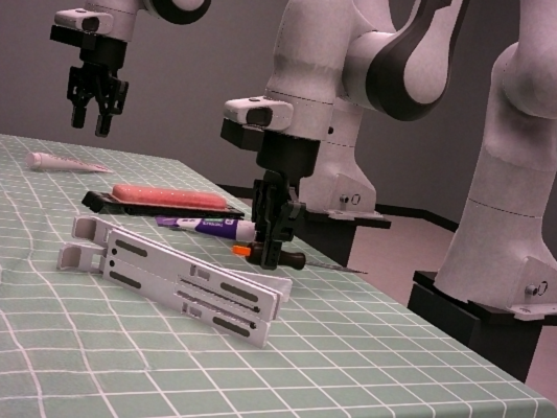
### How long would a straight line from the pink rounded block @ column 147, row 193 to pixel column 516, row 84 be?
57 cm

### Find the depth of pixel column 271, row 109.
89 cm

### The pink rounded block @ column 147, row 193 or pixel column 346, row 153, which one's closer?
The pink rounded block @ column 147, row 193

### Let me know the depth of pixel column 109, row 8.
124 cm

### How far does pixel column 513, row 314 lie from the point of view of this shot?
104 cm

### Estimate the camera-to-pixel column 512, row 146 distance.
105 cm

